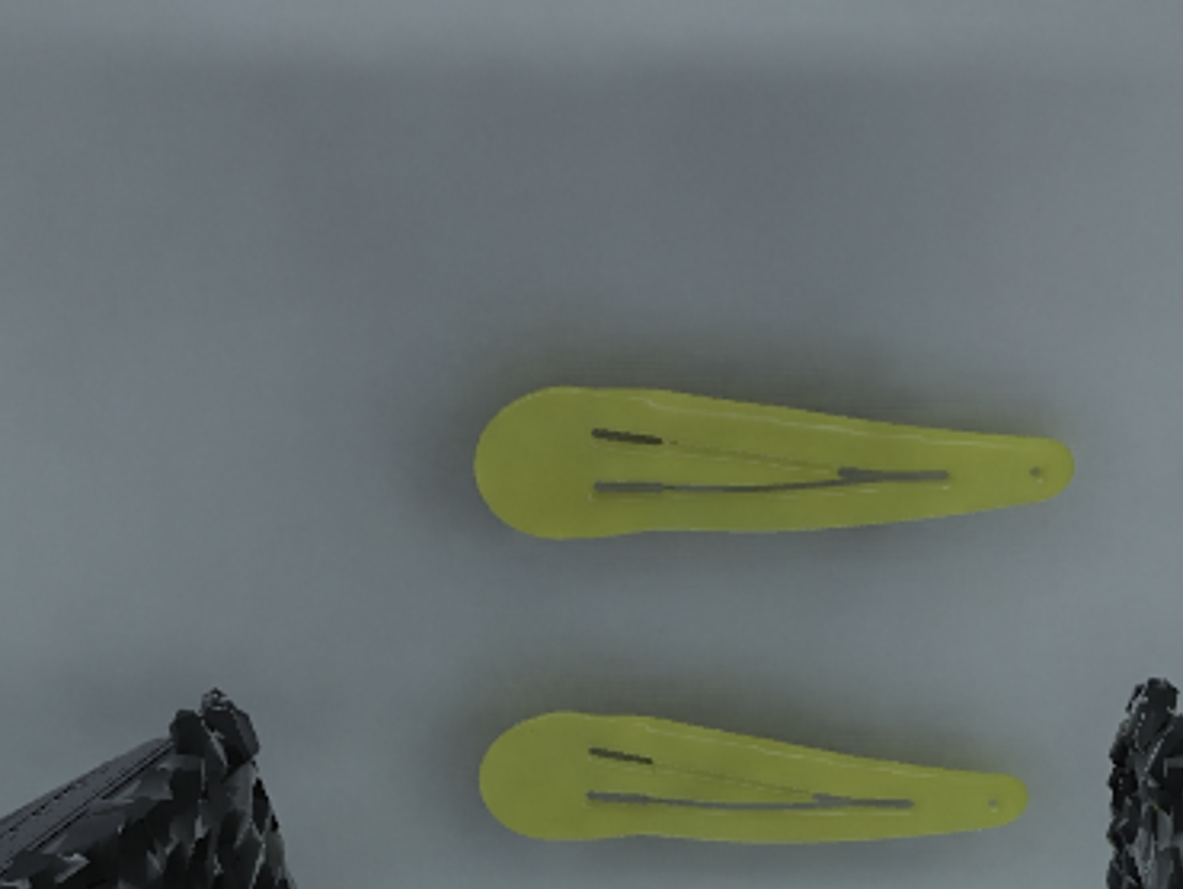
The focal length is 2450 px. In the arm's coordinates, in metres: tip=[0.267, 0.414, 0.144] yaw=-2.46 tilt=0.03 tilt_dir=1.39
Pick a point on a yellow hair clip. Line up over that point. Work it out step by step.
Yellow hair clip: pixel (759, 442)
Where the gripper would land: (750, 442)
Error right in the picture ≈ 0.000 m
Error up in the picture ≈ 0.000 m
Picture right, in the arm's axes = (cos(yaw), sin(yaw)) = (cos(-2.46), sin(-2.46)) = (-0.777, -0.630)
Picture up, in the arm's axes = (-sin(yaw), cos(yaw)) = (0.630, -0.777)
Move = error right · picture right + error up · picture up = 0.000 · (-0.777, -0.630) + 0.000 · (0.630, -0.777) = (0.000, 0.000) m
Goal = tip + move = (0.267, 0.414) + (0.000, 0.000) = (0.267, 0.414) m
Distance to move = √(0.000² + 0.000²) = 0.000 m
Already lined up (within 0.02 m)? 0.000 < 0.02, so yes
